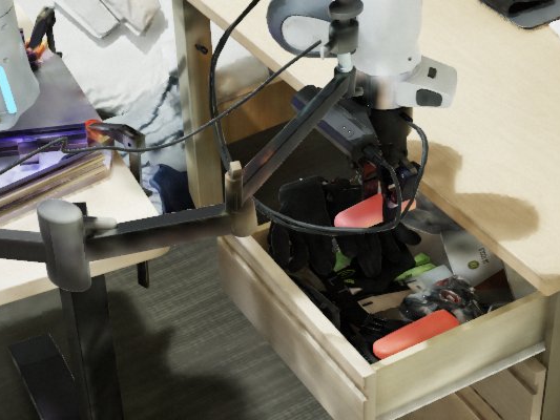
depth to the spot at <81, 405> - 2.21 meters.
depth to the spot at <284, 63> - 2.13 meters.
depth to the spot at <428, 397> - 1.87 meters.
